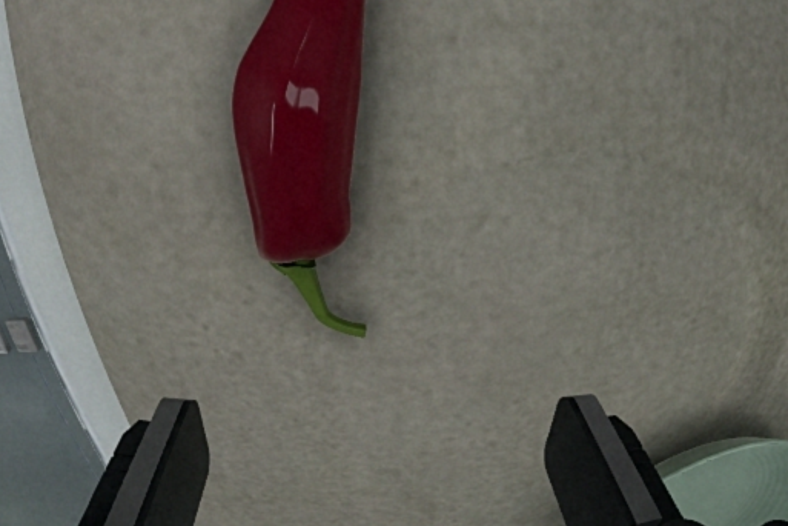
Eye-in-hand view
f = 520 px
> To line the hand up with the red pepper at (294, 59), how far left or right, and how far up or down? In inches, please.
left: 1.0 inches, up: 2.8 inches
> In the direction the fingers point, how far is the red pepper at (294, 59) ahead of the jaws? In inches, please.
approx. 3.1 inches
